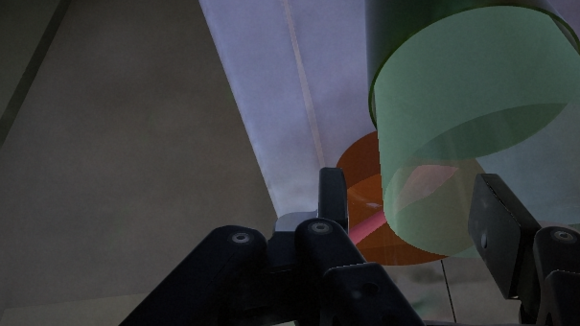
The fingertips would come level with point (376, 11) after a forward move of two inches.
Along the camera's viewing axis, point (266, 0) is eleven inches out.
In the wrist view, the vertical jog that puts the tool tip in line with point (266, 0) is two inches up.
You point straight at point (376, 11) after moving zero inches to the left and two inches up.
